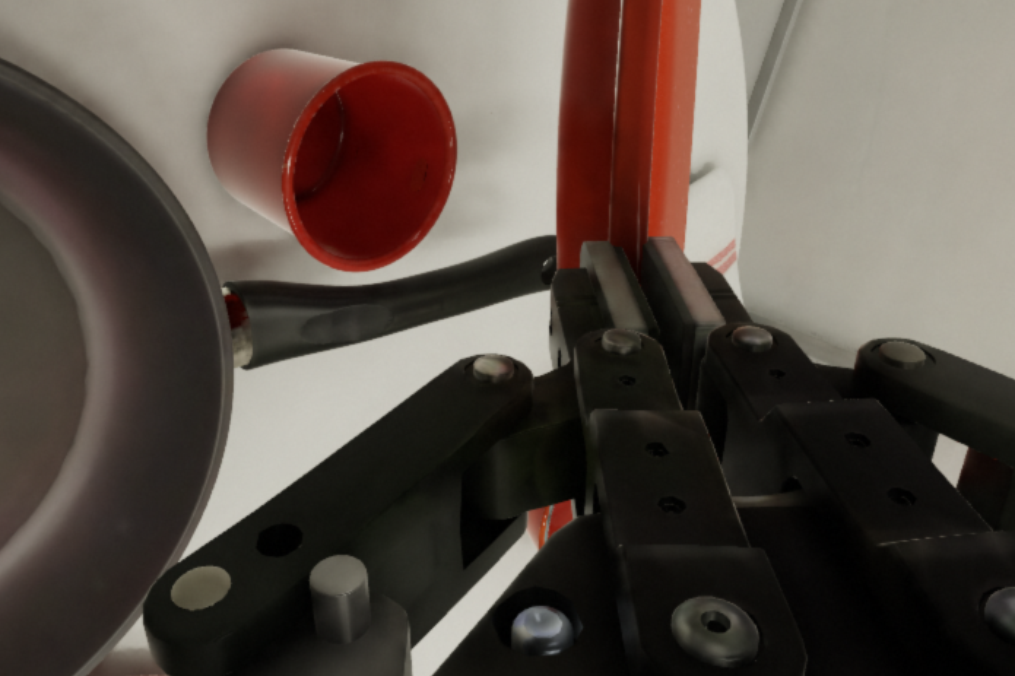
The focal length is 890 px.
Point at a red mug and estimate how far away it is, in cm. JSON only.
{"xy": [327, 181], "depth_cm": 46.1}
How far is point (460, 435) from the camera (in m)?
0.106
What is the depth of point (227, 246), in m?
0.440
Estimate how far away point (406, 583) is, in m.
0.104
